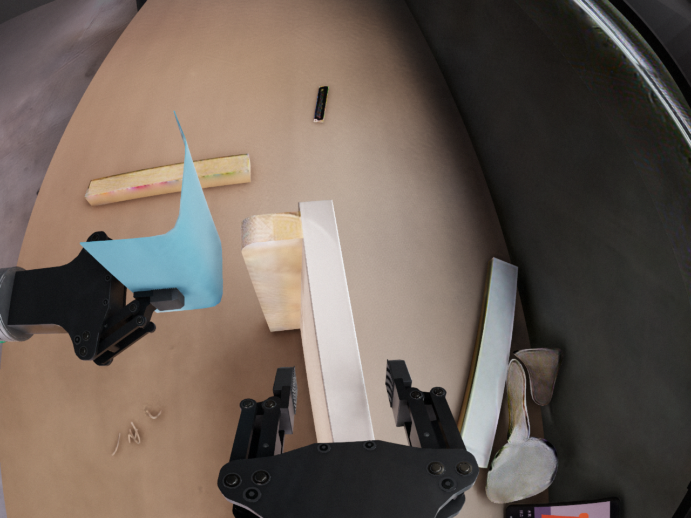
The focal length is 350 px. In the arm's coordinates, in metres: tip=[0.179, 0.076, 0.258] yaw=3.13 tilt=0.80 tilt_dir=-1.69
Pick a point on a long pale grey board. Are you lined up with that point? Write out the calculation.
Long pale grey board: at (491, 341)
Spot straight below the gripper: (317, 390)
Error right in the picture ≈ 0.227 m
Error up in the picture ≈ 0.043 m
Picture right, in the arm's axes = (cos(yaw), sin(yaw)) = (cos(3.13), sin(3.13)) = (-1.000, 0.012)
Picture up, in the arm's axes = (-sin(yaw), cos(yaw)) = (-0.012, -1.000)
Move = error right * picture right + error up * picture up = 0.227 * (-1.000, 0.012) + 0.043 * (-0.012, -1.000) = (-0.228, -0.040) m
New position = tip + move = (0.179, 0.076) + (-0.228, -0.040) = (-0.049, 0.036) m
Distance to move = sqrt((-0.228)^2 + (-0.040)^2) = 0.231 m
Lined up (within 0.02 m)? 0.231 >= 0.02, so no
